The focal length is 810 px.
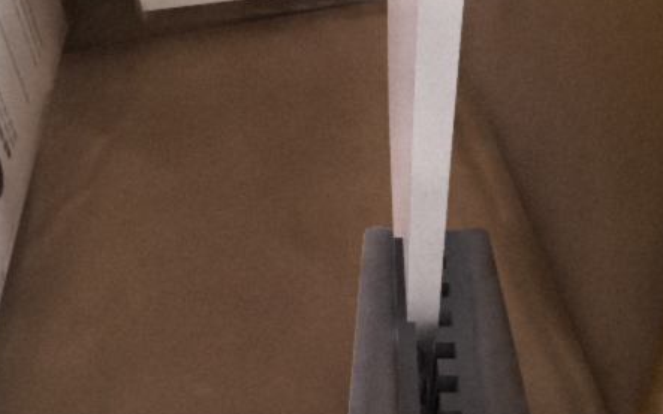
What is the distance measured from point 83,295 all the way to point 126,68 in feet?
0.29

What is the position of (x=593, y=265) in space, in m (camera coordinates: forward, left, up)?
(0.153, -0.050, -0.011)

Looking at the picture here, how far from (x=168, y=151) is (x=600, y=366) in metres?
0.12

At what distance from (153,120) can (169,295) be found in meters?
0.07

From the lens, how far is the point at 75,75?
0.819ft

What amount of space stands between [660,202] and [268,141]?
120mm

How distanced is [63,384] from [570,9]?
0.13m

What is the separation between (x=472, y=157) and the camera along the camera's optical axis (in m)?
0.21

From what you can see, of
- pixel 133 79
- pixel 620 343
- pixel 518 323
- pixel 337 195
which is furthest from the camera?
pixel 133 79

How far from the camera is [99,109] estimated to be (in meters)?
0.24

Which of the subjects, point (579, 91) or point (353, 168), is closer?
point (579, 91)

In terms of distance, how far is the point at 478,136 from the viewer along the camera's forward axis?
0.21 m

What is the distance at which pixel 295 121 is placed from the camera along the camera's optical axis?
226mm

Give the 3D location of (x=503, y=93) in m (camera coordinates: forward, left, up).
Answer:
(0.198, -0.043, 0.028)

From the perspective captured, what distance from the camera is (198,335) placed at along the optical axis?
0.18 m

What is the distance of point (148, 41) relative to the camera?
10.22 inches

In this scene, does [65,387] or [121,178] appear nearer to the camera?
[65,387]

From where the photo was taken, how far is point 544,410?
15.6 cm

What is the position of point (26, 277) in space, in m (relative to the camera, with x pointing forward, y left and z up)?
(0.194, 0.072, -0.016)

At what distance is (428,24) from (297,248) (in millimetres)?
135

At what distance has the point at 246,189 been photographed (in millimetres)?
208

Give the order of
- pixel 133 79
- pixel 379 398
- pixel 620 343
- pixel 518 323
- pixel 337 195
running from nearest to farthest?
1. pixel 379 398
2. pixel 620 343
3. pixel 518 323
4. pixel 337 195
5. pixel 133 79

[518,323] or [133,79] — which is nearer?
[518,323]
